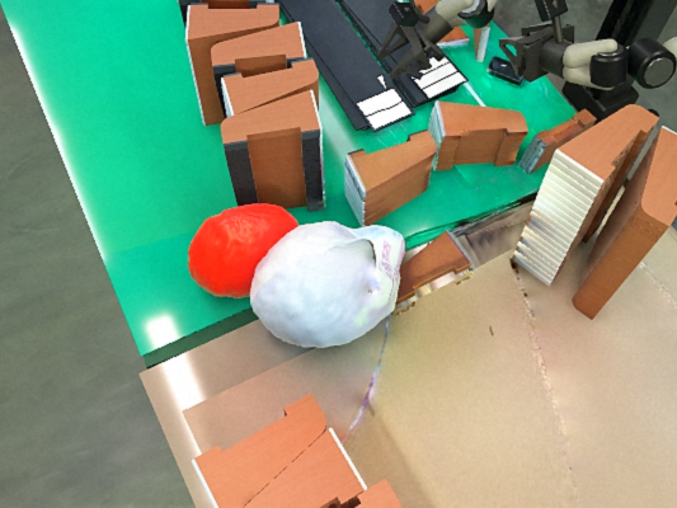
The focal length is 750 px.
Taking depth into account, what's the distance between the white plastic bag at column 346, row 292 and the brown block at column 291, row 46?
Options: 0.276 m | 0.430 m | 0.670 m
0.430 m
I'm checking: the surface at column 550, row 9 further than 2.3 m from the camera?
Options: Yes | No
No
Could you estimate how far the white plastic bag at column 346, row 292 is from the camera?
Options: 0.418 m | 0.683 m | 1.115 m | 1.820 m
1.115 m
